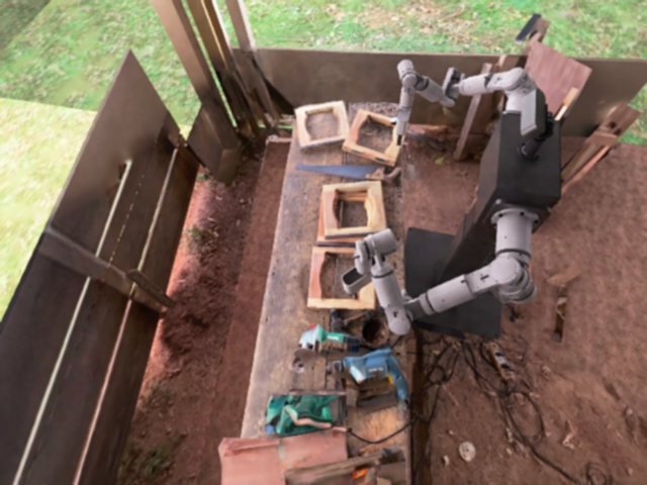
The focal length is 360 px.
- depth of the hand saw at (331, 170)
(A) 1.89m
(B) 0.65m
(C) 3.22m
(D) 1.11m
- (A)
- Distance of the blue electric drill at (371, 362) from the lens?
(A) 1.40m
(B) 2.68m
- (A)
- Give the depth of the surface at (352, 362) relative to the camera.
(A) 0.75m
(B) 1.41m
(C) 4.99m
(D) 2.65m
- (B)
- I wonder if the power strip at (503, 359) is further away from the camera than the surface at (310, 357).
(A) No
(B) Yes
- (B)
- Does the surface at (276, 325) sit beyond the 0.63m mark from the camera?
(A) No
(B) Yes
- (B)
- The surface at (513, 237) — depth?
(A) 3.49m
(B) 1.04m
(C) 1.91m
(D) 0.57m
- (B)
